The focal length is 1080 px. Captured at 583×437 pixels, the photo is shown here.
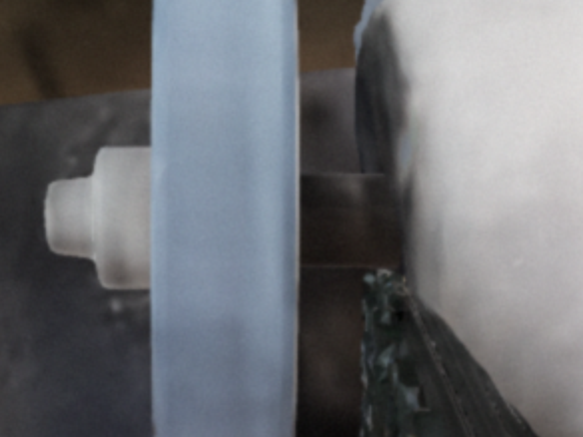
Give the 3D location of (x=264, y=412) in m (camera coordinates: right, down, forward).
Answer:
(-0.003, 0.020, 0.110)

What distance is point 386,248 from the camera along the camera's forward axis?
17.1cm

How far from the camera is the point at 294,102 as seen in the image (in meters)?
0.11

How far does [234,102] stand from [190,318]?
22 millimetres

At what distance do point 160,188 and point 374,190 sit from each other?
0.226ft

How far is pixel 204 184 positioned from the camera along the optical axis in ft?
0.35

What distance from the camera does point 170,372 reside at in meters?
0.11

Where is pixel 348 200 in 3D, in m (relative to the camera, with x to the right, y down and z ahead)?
(0.009, -0.003, 0.170)

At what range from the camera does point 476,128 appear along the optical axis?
0.429 ft

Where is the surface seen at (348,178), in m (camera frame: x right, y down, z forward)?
(0.009, -0.006, 0.173)

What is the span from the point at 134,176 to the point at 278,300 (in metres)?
0.07

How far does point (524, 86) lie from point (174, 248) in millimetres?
51

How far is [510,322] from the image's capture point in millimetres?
125

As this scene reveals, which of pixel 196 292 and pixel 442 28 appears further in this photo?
pixel 442 28

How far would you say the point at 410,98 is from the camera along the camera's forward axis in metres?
0.14

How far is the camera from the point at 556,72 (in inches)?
5.28

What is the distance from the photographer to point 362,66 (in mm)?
188

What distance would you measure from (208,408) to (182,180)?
0.02 meters
